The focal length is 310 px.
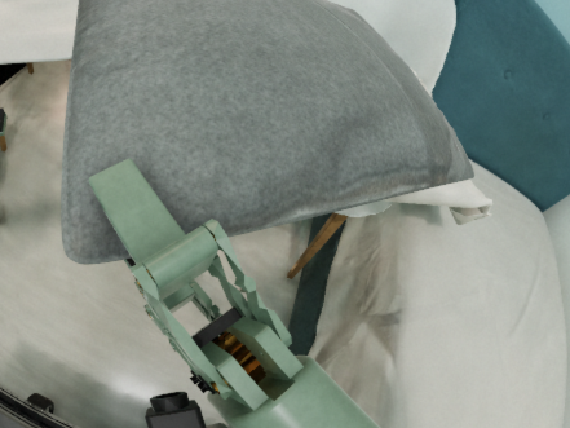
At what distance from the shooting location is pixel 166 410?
0.346 ft

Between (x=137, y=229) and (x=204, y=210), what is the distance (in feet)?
0.13

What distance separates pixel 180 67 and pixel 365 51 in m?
0.18

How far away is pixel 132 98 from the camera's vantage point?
14.2 cm

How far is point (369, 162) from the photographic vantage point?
202 millimetres

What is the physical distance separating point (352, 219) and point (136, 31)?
2.348 feet

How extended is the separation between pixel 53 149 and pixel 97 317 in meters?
0.55

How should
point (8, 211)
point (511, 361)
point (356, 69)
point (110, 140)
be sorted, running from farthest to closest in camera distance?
point (8, 211)
point (511, 361)
point (356, 69)
point (110, 140)

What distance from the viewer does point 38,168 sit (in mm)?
720

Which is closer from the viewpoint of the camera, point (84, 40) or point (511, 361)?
point (84, 40)

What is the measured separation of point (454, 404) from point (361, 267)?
0.35m

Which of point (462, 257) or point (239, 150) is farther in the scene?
point (462, 257)

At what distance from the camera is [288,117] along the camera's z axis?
17.6cm

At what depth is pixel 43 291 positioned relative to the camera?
609 mm

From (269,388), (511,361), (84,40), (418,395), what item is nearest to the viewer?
(269,388)

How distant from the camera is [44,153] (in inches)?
29.43

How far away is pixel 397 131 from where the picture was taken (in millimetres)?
230

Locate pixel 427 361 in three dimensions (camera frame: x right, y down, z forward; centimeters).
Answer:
(24.9, 25.7, 45.7)

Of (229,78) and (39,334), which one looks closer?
(229,78)

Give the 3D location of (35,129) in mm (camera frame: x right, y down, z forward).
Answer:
(-827, -262, 757)

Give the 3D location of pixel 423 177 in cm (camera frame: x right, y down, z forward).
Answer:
(11.9, -2.8, 24.5)

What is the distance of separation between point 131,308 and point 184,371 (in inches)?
8.44

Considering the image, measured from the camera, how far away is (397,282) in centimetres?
52.7
